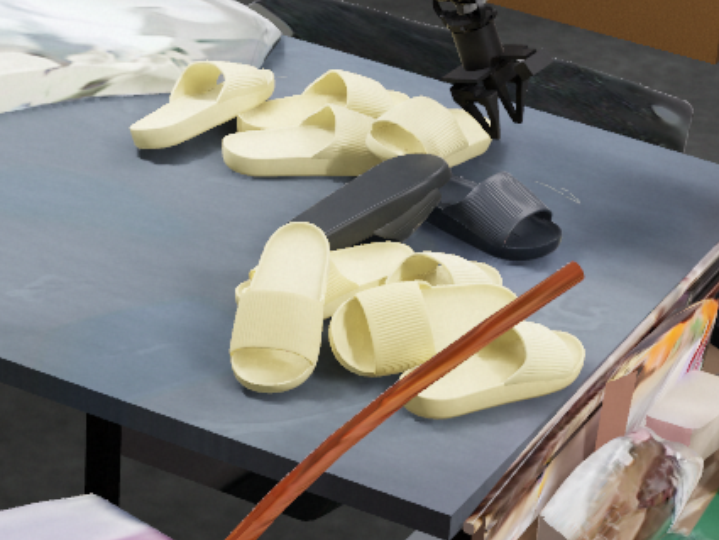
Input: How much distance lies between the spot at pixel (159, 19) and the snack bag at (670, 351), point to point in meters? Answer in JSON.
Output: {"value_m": 1.03}
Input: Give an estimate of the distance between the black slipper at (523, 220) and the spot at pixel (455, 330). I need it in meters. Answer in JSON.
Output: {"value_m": 0.34}
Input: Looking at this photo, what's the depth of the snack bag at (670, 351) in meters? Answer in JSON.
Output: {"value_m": 3.59}
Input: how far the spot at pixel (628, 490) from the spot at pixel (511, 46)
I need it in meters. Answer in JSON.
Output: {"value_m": 0.67}
